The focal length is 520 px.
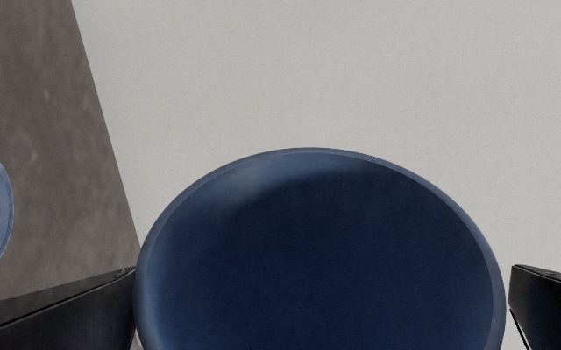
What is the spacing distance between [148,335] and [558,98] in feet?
2.372

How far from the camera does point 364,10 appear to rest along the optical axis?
0.610 meters

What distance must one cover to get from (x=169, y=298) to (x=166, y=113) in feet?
1.971

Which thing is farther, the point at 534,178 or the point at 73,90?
the point at 534,178

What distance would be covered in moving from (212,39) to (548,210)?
59.8 cm

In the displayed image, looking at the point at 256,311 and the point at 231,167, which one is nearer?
the point at 231,167

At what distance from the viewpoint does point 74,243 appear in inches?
23.72

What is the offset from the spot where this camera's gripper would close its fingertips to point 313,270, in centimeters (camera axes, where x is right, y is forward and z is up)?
(0.0, 5.1, -0.5)

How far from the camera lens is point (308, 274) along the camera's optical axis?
0.580ft

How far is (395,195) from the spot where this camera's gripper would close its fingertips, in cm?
3.7

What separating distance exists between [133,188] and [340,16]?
410 millimetres

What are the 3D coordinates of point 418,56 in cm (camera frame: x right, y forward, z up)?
(17.3, 65.0, 14.9)

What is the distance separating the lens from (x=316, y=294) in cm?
18.3

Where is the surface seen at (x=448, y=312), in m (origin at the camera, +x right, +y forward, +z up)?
(0.044, 0.136, -0.036)

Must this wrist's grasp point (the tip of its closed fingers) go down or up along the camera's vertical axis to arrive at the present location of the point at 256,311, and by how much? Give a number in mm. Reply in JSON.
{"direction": "down", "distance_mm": 20}

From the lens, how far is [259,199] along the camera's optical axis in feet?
0.504

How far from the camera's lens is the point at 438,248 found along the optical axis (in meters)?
0.139

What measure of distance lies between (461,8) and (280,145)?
11.64 inches

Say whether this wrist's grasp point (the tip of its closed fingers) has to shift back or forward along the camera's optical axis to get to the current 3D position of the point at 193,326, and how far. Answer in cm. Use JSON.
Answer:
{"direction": "forward", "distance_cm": 2.5}

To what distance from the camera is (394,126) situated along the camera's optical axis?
0.723 metres

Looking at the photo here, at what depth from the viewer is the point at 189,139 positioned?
2.421ft

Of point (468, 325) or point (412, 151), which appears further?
point (412, 151)

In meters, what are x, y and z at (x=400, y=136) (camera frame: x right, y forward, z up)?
(0.170, 0.735, 0.055)

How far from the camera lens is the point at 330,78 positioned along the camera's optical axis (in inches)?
26.42

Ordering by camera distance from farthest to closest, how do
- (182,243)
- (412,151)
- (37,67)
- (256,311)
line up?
(412,151), (37,67), (256,311), (182,243)

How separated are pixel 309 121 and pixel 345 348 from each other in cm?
54.2

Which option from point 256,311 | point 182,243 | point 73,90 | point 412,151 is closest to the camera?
point 182,243
